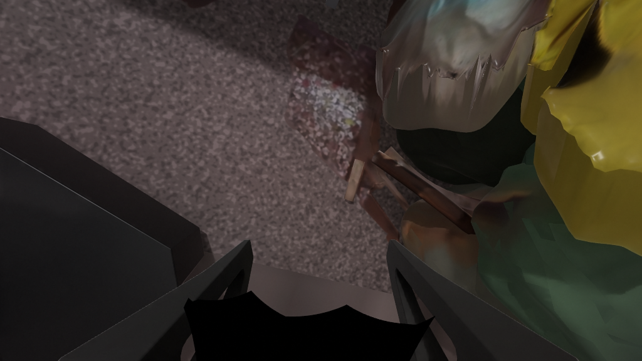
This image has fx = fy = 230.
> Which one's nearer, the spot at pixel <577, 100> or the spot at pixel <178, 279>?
the spot at pixel <577, 100>
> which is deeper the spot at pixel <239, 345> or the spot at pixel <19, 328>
the spot at pixel <19, 328>
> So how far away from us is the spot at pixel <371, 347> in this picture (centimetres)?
about 1.5 cm
